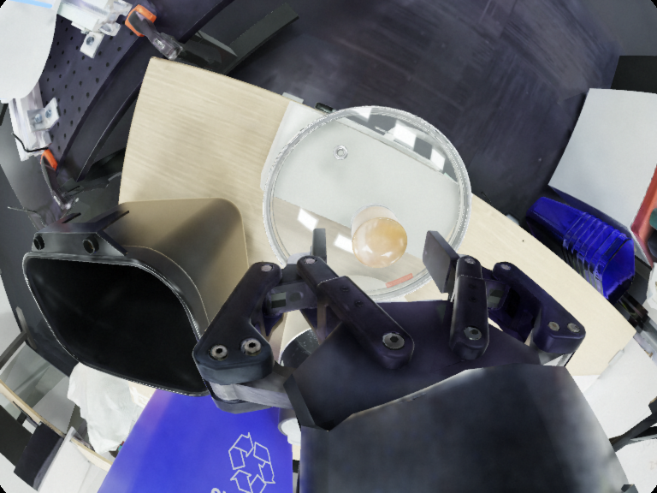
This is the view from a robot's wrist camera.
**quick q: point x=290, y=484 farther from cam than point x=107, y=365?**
Yep.

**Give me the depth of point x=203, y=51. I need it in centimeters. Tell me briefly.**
Somewhere near 28.6 centimeters.

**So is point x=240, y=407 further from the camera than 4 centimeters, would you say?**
Yep.

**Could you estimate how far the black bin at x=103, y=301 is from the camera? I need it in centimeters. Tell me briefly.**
It's roughly 24.3 centimeters from the lens.

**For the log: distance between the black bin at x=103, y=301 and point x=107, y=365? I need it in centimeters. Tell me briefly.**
Best guess: 8.8 centimeters.

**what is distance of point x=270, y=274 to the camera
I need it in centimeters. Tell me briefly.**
10.9 centimeters.

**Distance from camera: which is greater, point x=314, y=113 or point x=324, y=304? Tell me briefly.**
The more distant is point x=314, y=113.

